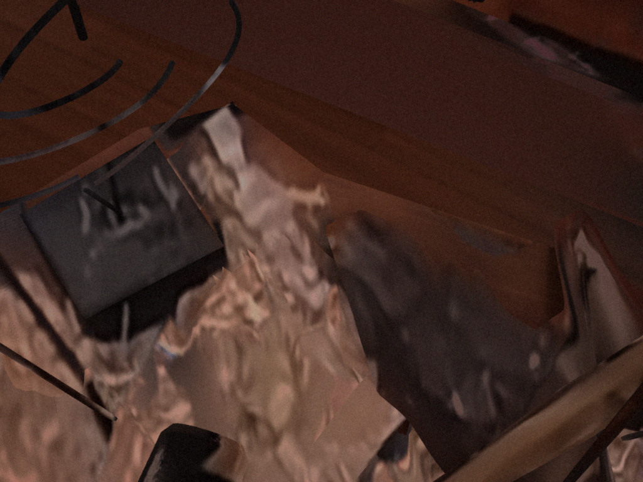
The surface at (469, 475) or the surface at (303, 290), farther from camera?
the surface at (303, 290)
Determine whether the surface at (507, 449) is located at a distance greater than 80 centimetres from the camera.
nope
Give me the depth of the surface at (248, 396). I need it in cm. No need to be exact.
41 centimetres
